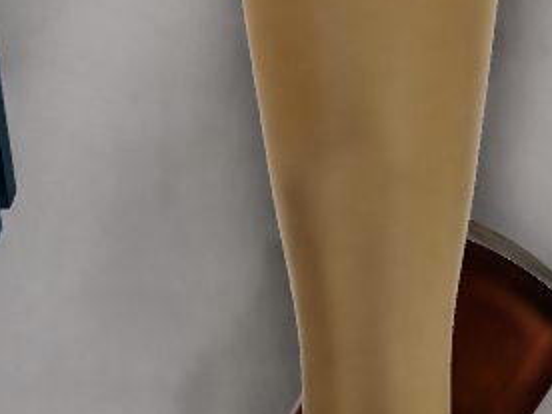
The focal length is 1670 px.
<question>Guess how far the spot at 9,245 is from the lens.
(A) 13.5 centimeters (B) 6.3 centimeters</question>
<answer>A</answer>
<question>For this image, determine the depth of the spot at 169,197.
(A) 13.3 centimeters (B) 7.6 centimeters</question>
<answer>A</answer>
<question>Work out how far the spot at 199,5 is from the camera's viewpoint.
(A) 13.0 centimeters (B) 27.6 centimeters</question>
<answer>A</answer>
